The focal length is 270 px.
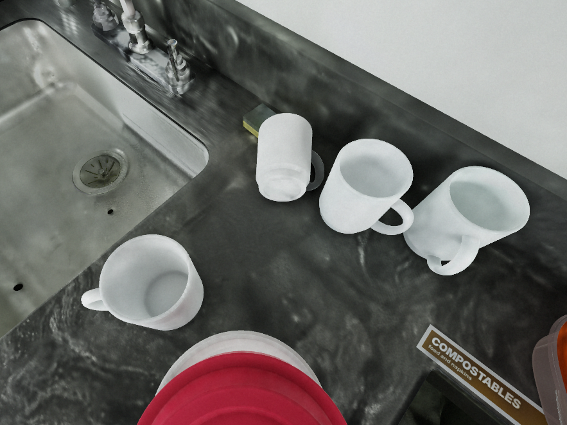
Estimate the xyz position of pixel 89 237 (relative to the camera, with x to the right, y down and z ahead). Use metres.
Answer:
(-0.370, 0.051, 0.451)

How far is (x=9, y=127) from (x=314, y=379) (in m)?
0.81

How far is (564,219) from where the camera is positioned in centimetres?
30.9

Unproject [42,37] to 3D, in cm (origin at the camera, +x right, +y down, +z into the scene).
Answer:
(-50.3, -35.3, 53.6)

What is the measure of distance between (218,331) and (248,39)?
1.288ft

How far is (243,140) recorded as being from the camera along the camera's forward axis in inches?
16.43

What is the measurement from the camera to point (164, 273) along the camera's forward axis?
28.9 centimetres

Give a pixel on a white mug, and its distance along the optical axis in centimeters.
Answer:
(165, 296), 27.8 centimeters

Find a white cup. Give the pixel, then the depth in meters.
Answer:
(278, 148), 0.328 meters

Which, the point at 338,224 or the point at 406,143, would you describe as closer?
the point at 338,224

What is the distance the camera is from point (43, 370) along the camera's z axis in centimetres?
22.6

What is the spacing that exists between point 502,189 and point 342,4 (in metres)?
0.26

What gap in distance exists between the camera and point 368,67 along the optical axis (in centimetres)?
36.0

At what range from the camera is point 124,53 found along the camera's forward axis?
18.50 inches

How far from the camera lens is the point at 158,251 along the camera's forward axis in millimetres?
249

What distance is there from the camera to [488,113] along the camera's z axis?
1.038 ft

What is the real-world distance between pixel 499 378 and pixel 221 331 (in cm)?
29.9

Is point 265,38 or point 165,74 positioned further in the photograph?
point 165,74

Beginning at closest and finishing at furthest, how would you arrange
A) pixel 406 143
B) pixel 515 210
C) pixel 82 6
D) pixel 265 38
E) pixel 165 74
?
pixel 515 210, pixel 406 143, pixel 265 38, pixel 165 74, pixel 82 6
